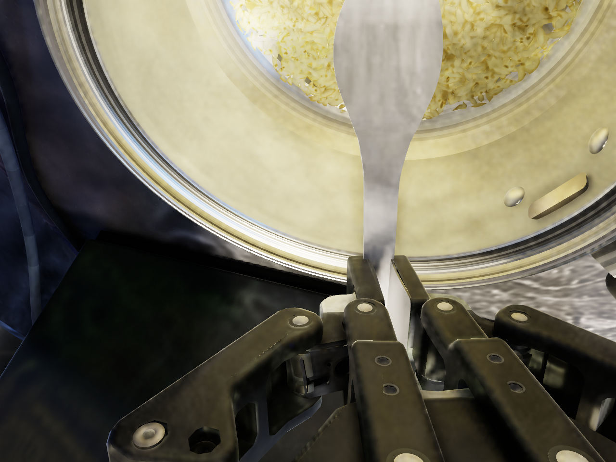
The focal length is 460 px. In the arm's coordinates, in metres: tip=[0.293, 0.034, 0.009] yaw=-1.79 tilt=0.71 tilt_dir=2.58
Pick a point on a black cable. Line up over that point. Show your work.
Black cable: at (31, 173)
Spot straight below the gripper: (410, 105)
Gap right in the picture ≈ -0.294 m
Gap up in the picture ≈ -0.152 m
Picture right, in the arm's axes = (cos(yaw), sin(yaw)) = (cos(-1.79), sin(-1.79)) = (-0.217, -0.976)
Picture up, in the arm's axes = (-sin(yaw), cos(yaw)) = (0.976, -0.217)
Move = gap right · picture right + gap up · picture up = -0.294 · (-0.217, -0.976) + (-0.152) · (0.976, -0.217) = (-0.085, 0.320) m
Goal = tip + move = (0.293, 0.034) + (-0.085, 0.320) = (0.208, 0.354) m
Distance to move = √((-0.085)² + 0.320²) = 0.331 m
Lined up before the move (within 0.02 m)? 0.331 ≥ 0.02, so no
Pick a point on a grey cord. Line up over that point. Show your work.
Grey cord: at (19, 186)
Spot straight below the gripper: (410, 105)
Gap right in the picture ≈ -0.279 m
Gap up in the picture ≈ -0.133 m
Picture right, in the arm's axes = (cos(yaw), sin(yaw)) = (cos(-1.79), sin(-1.79)) = (-0.217, -0.976)
Picture up, in the arm's axes = (-sin(yaw), cos(yaw)) = (0.976, -0.217)
Move = gap right · picture right + gap up · picture up = -0.279 · (-0.217, -0.976) + (-0.133) · (0.976, -0.217) = (-0.069, 0.301) m
Goal = tip + move = (0.293, 0.034) + (-0.069, 0.301) = (0.224, 0.335) m
Distance to move = √((-0.069)² + 0.301²) = 0.309 m
Lined up before the move (within 0.02 m)? 0.309 ≥ 0.02, so no
